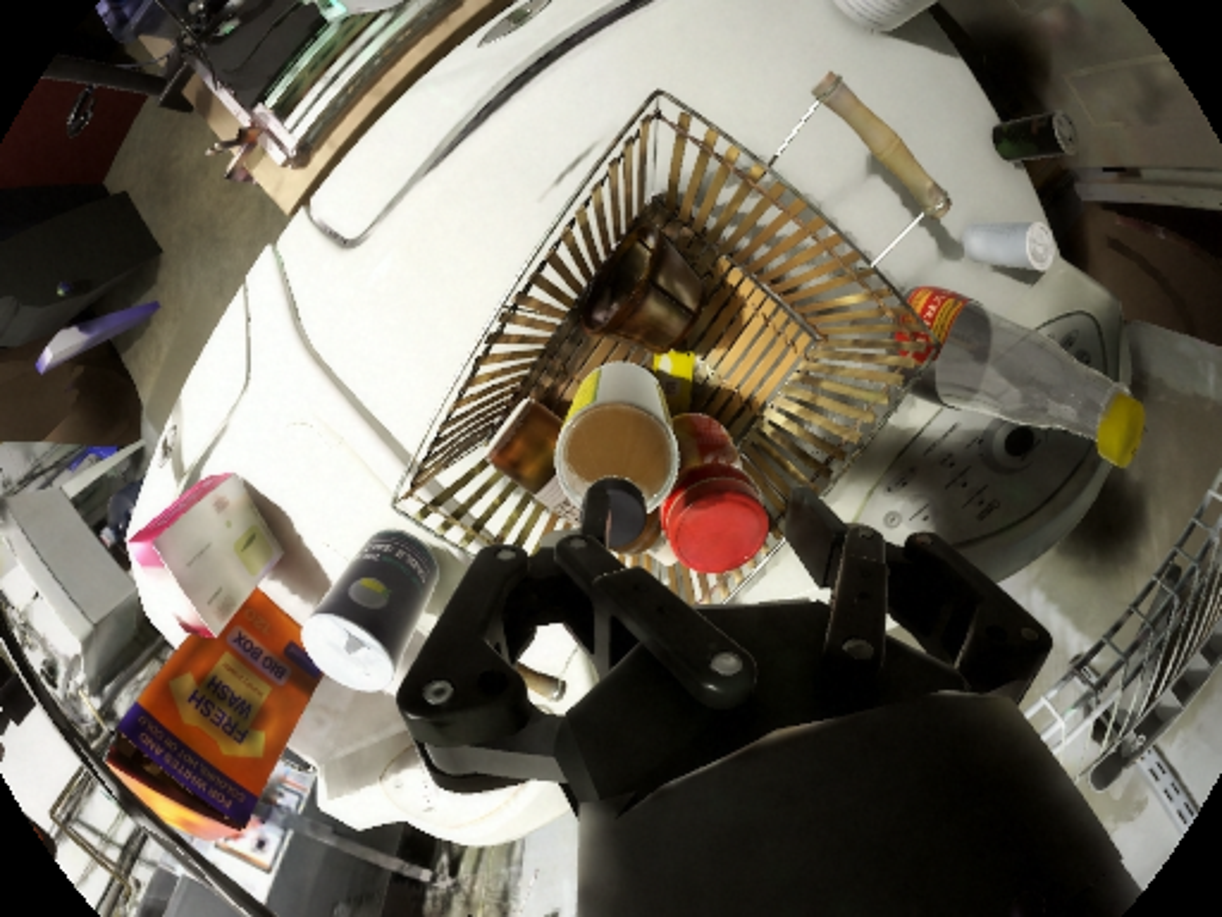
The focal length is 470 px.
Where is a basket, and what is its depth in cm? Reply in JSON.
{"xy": [917, 185], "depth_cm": 20.4}
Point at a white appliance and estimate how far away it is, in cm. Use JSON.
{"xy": [466, 68], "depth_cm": 31.5}
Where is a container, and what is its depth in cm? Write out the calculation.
Pixel: (607, 407)
Opposite edges: (558, 438), (675, 438)
Size in pixels = 675 - 558 = 117 px
Actual size ≈ 6.2 cm
Depth = focal length * actual size / size in pixels = 470 * 6.2 / 117 = 24.9 cm
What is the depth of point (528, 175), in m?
0.317
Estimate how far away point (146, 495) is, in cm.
48.5
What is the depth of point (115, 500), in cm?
101.9
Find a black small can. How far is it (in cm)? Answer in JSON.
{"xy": [1020, 144], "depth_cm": 25.2}
